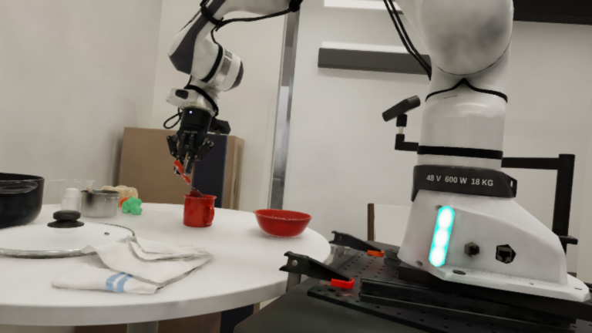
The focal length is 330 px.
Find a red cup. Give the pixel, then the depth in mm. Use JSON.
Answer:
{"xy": [193, 206], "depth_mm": 878}

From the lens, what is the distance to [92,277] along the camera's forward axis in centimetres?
45.4

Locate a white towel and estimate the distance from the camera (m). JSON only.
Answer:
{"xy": [139, 267], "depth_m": 0.483}

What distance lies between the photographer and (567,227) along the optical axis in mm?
655

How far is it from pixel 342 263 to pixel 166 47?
1861mm

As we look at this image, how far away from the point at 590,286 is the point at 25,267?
2.957ft

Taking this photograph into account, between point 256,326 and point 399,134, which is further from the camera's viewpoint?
point 399,134

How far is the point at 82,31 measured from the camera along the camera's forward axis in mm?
1370

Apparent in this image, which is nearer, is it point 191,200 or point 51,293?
point 51,293

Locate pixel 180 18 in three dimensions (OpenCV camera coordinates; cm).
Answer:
(-69.5, -89.5, 197.4)

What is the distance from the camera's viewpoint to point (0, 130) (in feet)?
3.466

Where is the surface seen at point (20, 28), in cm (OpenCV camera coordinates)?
(-92.1, -46.2, 109.3)

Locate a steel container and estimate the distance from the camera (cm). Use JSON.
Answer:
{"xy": [99, 200], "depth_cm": 88.2}

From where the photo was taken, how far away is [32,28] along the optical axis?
44.82 inches

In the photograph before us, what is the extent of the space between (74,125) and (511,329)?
5.184 feet

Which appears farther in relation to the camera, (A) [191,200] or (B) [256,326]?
(A) [191,200]

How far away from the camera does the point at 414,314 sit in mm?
394

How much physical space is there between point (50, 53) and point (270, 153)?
3.602ft

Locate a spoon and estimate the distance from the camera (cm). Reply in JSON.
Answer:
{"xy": [176, 164], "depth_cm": 80.9}

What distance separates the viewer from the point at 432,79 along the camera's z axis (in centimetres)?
53.2

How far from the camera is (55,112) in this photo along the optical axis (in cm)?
126.9
